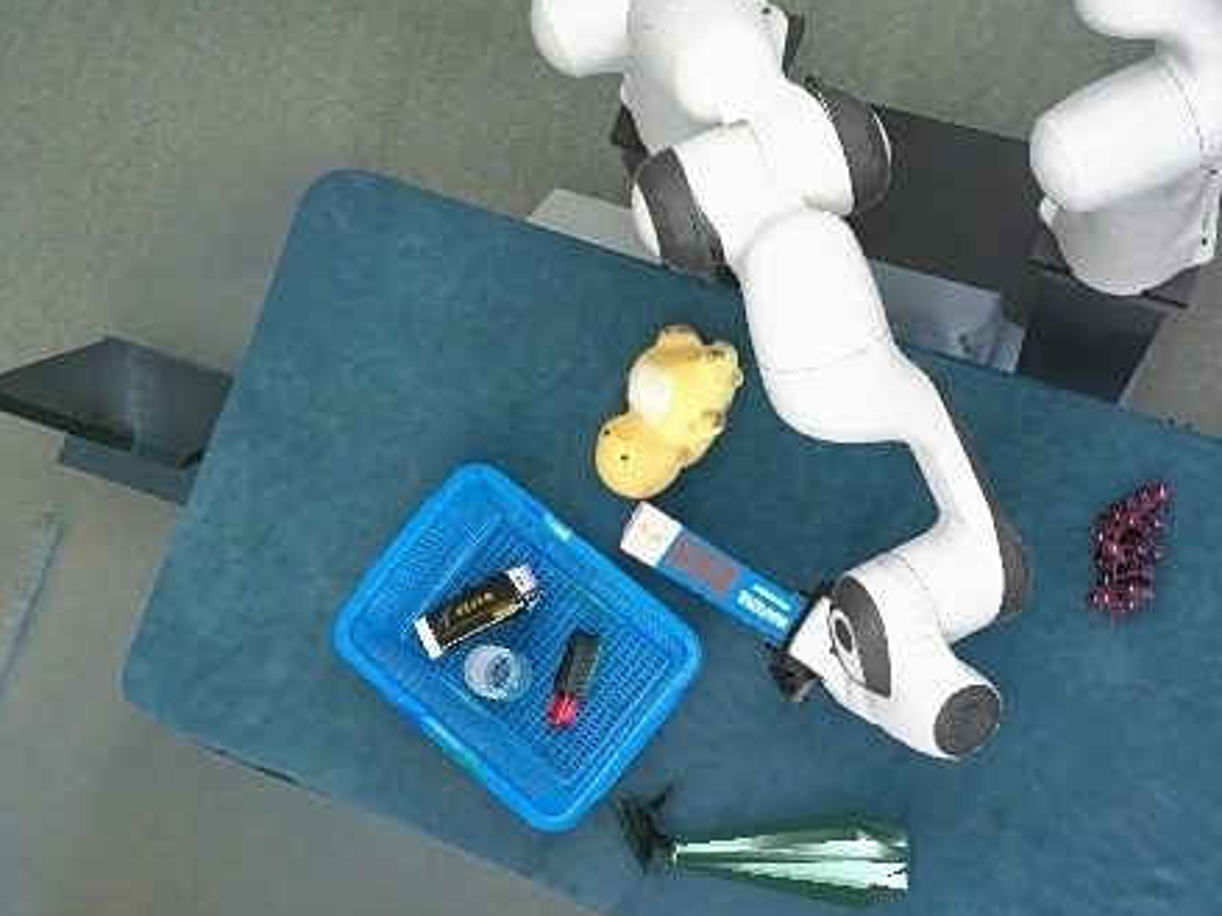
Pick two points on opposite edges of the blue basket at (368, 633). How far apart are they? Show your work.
Physical size ≈ 34.7 cm
Edges: (392, 544), (637, 748)
Size in pixels = √((637 − 392)² + (748 − 544)²) = 319 px
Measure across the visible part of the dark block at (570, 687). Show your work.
Physical size ≈ 10.6 cm
Edges: (557, 726), (590, 635)
Size in pixels = √((590 − 557)² + (726 − 635)²) = 97 px
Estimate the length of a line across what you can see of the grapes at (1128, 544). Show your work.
Physical size ≈ 12.9 cm
Edges: (1121, 617), (1133, 495)
Size in pixels = √((1133 − 1121)² + (617 − 495)²) = 123 px
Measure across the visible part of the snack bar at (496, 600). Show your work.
Physical size ≈ 14.6 cm
Edges: (423, 640), (537, 579)
Size in pixels = √((537 − 423)² + (640 − 579)²) = 129 px
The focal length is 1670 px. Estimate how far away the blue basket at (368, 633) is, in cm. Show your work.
Depth = focal length × physical size ÷ size in pixels = 1670 × 34.7 ÷ 319 = 181.7 cm
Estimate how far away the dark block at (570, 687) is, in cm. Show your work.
Depth = focal length × physical size ÷ size in pixels = 1670 × 10.6 ÷ 97 = 182.5 cm
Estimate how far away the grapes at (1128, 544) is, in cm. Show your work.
Depth = focal length × physical size ÷ size in pixels = 1670 × 12.9 ÷ 123 = 175.1 cm
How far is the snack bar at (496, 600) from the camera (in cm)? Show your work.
Depth = focal length × physical size ÷ size in pixels = 1670 × 14.6 ÷ 129 = 189.0 cm
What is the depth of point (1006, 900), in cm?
173.1
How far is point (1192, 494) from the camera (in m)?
1.76
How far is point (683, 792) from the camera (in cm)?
182.3
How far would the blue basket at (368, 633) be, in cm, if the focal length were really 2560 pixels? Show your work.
Depth = focal length × physical size ÷ size in pixels = 2560 × 34.7 ÷ 319 = 278.5 cm
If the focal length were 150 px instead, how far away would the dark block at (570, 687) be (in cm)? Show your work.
Depth = focal length × physical size ÷ size in pixels = 150 × 10.6 ÷ 97 = 16.4 cm
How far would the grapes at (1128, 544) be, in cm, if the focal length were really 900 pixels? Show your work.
Depth = focal length × physical size ÷ size in pixels = 900 × 12.9 ÷ 123 = 94.4 cm
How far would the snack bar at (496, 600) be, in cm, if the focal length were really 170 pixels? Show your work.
Depth = focal length × physical size ÷ size in pixels = 170 × 14.6 ÷ 129 = 19.2 cm
